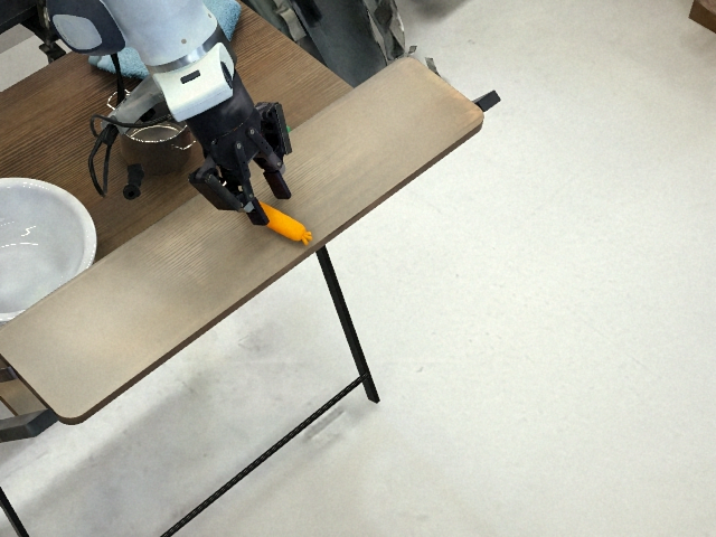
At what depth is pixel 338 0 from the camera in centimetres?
257.4

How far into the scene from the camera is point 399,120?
163.7 centimetres

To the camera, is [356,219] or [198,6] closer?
[198,6]

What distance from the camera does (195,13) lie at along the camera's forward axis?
136.8 centimetres

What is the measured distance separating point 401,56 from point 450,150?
1.033 m

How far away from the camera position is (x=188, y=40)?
4.486 feet

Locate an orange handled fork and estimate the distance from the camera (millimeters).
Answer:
(286, 226), 1515 millimeters

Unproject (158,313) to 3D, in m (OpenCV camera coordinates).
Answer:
(-0.213, 0.048, 1.457)

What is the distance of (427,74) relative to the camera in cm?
168.4

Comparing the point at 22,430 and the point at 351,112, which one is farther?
the point at 351,112

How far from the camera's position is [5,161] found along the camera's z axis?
1742 mm

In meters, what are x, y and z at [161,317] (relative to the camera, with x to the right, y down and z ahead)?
(-0.209, 0.052, 1.455)

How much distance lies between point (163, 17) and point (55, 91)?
51.9 centimetres

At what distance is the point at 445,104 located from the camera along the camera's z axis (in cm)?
165.6

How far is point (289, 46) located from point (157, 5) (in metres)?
0.562

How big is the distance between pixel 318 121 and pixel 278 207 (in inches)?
5.48

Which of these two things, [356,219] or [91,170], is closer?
[91,170]

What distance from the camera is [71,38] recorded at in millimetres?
1416
